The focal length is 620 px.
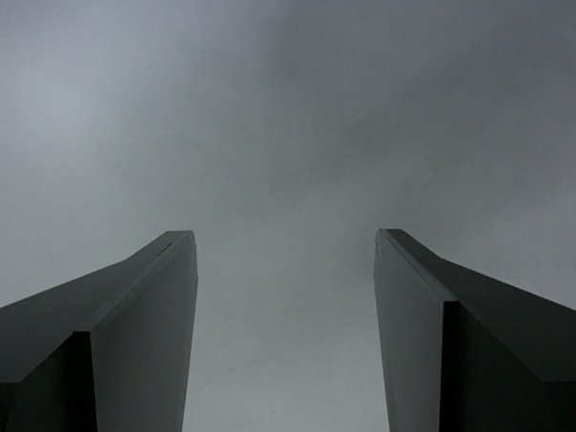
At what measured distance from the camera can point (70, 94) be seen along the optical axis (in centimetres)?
18.0

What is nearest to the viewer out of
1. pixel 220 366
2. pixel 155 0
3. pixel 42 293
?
pixel 42 293

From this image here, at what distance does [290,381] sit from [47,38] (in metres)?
0.151

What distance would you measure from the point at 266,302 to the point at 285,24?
0.099 metres

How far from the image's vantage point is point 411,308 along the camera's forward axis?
9.9 centimetres

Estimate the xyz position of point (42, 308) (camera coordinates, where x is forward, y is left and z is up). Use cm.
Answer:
(7.9, 3.1, -1.2)

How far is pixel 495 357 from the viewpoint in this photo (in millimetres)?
70

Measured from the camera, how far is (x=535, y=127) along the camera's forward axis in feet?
0.621

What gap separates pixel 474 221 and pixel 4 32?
0.154 meters

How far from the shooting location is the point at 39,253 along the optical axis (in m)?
0.209

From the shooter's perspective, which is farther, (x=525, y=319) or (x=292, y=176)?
(x=292, y=176)

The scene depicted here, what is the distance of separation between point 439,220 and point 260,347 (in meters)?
0.082

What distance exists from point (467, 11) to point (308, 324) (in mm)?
120

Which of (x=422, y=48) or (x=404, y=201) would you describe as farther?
(x=404, y=201)

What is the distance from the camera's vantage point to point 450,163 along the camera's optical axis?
195 mm

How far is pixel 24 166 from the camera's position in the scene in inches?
7.56

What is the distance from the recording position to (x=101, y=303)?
81mm

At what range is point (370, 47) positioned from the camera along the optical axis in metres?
0.175

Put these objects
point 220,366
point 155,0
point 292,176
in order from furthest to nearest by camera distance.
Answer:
point 220,366
point 292,176
point 155,0

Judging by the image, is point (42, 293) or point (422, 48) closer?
point (42, 293)

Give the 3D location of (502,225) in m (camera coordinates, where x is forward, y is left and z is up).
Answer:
(0.208, -0.072, -0.003)

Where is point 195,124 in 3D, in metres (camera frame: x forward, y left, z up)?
(0.186, 0.028, 0.028)

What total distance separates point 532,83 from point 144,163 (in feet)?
0.389
